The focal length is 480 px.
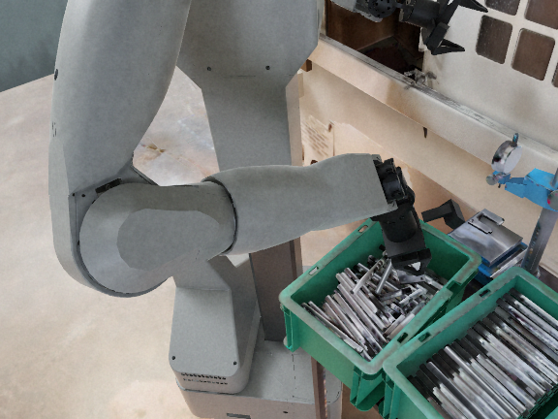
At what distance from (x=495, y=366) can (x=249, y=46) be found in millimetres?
657

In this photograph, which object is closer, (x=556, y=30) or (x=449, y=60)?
(x=556, y=30)

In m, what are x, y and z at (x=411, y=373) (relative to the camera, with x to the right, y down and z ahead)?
(0.215, 0.267, 0.786)

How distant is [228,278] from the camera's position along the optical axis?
4.557 ft

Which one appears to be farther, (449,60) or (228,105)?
(449,60)

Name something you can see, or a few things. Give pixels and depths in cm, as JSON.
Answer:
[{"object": "blue dial gauge stand", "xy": [553, 189], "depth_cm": 80.8}, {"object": "metal shaft", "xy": [541, 379], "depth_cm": 73.8}]

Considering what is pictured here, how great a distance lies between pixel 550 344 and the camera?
0.789m

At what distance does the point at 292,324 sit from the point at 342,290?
11.1cm

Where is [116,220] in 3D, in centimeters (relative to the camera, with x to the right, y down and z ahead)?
(-14.6, 1.0, 43.1)

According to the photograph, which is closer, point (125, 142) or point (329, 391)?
point (125, 142)

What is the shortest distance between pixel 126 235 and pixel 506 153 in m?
0.682

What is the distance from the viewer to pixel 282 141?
3.045ft

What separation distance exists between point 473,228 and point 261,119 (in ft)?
1.675

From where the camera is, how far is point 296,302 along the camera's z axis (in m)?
0.867

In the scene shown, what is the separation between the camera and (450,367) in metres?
0.785

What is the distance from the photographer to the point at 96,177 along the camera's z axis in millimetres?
436

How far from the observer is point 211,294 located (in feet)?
4.561

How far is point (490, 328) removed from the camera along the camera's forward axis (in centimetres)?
81.3
